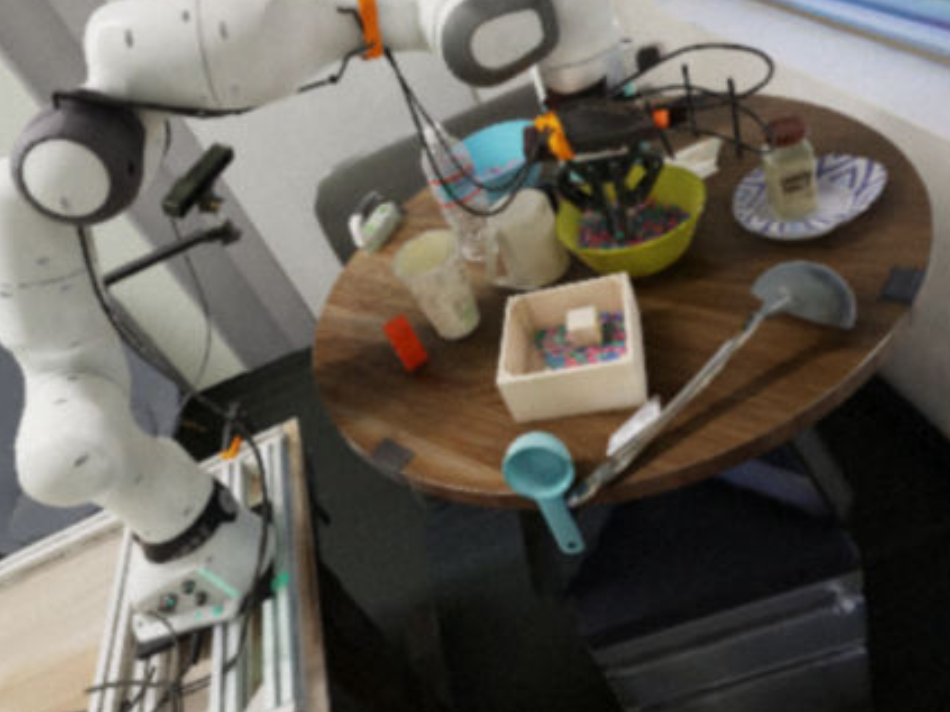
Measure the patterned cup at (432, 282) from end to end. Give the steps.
True span ≈ 13.4 cm
Opposite edges: (420, 233), (447, 338)
Apparent span = √((447 - 420)² + (338 - 233)²) = 108 px
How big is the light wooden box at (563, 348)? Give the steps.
True span ≈ 14.1 cm
Opposite edges: (501, 357), (642, 337)
Apparent span = √((642 - 501)² + (357 - 337)²) = 142 px
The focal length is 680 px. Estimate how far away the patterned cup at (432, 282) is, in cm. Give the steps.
Distance from the camera = focal length · true span / apparent span = 680 · 13.4 / 108 = 84.4 cm
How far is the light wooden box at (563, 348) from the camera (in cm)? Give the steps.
Distance from the camera = focal length · true span / apparent span = 680 · 14.1 / 142 = 67.5 cm
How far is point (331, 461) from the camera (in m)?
2.294
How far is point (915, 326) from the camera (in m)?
1.390
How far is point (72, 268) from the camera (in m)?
0.688
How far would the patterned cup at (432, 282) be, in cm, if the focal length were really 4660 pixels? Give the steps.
Distance from the camera = focal length · true span / apparent span = 4660 · 13.4 / 108 = 578.2 cm
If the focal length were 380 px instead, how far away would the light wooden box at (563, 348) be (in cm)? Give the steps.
Distance from the camera = focal length · true span / apparent span = 380 · 14.1 / 142 = 37.7 cm
